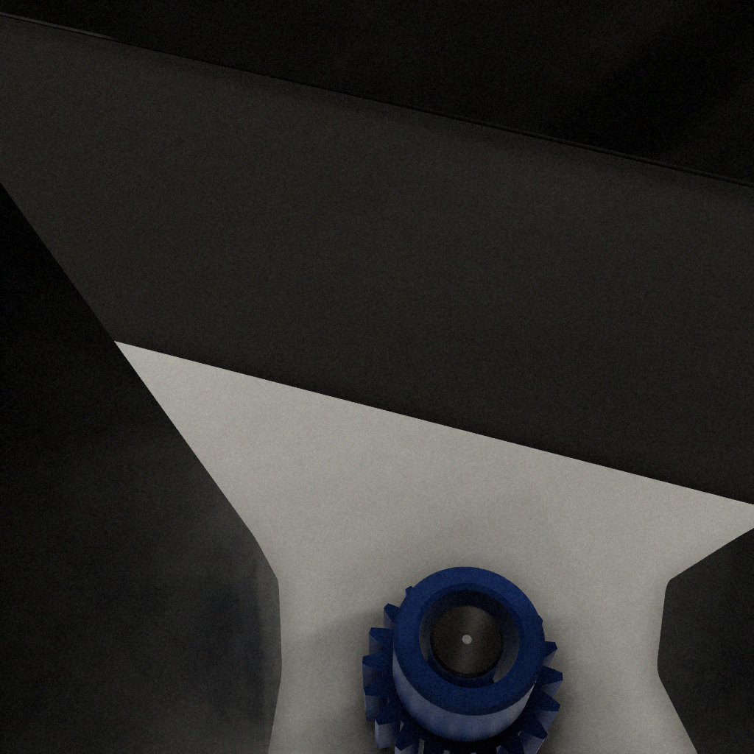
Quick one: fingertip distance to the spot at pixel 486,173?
about 10.6 centimeters
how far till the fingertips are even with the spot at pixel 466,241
about 8.1 centimeters
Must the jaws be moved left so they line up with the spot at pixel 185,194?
yes
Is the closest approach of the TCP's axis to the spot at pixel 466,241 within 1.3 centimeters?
no
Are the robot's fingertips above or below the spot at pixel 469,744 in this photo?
above
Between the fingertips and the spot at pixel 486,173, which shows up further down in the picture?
the fingertips
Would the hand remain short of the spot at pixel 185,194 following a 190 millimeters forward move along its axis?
no
